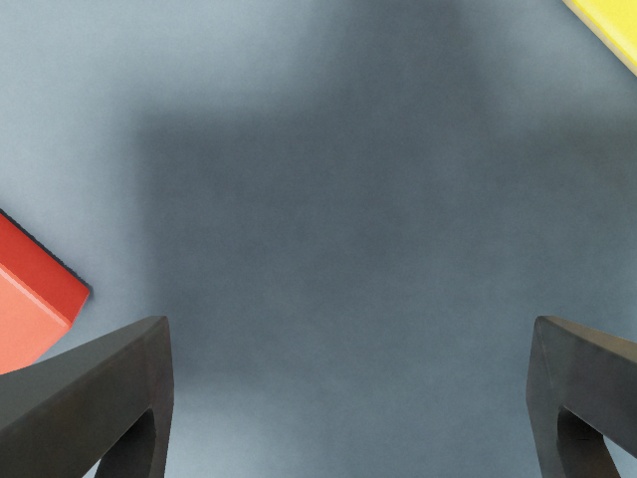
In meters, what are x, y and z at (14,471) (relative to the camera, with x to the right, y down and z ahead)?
(-0.023, 0.017, 0.061)

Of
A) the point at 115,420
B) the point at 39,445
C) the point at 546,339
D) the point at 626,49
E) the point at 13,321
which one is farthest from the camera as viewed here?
the point at 13,321

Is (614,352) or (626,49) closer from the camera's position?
(614,352)

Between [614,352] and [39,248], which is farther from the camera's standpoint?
[39,248]

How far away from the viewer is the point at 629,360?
3.35 inches

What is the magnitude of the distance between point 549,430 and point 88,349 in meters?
0.061

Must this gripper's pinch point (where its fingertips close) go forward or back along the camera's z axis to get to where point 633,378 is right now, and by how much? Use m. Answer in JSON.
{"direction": "back", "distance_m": 0.036}

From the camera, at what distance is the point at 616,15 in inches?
5.19

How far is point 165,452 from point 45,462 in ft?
0.156

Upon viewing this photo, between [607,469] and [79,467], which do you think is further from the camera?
[607,469]

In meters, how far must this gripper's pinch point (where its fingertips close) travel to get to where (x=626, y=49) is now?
0.067

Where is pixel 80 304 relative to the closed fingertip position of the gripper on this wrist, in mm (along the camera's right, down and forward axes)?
(-52, -4, 44)

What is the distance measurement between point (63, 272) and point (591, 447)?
10.7 centimetres

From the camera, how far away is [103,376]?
0.083m

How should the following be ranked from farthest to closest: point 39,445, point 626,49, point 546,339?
point 626,49, point 546,339, point 39,445

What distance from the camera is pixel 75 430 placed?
75 mm

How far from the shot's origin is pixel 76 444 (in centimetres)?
7.5

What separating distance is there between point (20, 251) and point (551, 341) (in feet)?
0.335

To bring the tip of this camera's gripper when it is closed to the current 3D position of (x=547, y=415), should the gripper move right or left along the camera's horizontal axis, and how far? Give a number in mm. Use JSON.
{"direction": "right", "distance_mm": 26}

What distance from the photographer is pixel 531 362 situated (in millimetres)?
118

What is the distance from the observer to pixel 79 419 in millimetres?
76

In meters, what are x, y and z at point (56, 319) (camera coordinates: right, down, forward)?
(-0.050, 0.015, 0.156)

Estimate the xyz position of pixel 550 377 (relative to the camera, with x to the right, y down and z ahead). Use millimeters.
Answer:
(31, 18, 109)

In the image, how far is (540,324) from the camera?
0.373 ft

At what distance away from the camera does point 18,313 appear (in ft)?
0.508

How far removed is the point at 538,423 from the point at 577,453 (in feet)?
0.033
